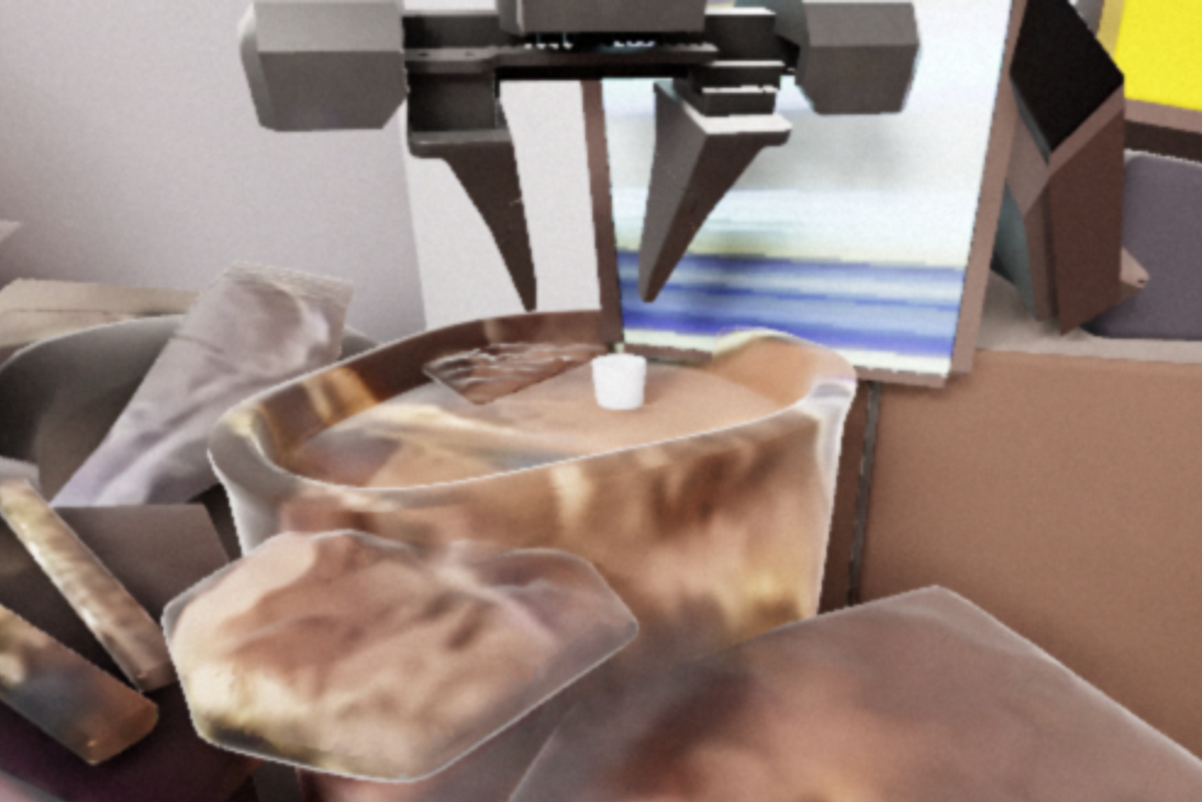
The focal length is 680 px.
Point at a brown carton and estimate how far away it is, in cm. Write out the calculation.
Pixel: (1047, 57)
Endpoints: (1014, 99), (1096, 38)
Apparent size = sqrt((1096 - 1014)^2 + (99 - 38)^2) = 102 px
Real size ≈ 3.6 cm
Distance = focal length * real size / apparent size = 680 * 3.6 / 102 = 24.0 cm
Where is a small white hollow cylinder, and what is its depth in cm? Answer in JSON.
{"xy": [627, 388], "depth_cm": 26.6}
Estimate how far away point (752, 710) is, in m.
0.161
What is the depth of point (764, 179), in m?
0.295
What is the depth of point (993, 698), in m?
0.165
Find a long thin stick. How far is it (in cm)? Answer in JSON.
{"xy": [101, 598], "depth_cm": 22.8}
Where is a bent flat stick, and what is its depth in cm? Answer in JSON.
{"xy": [20, 649], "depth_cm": 19.4}
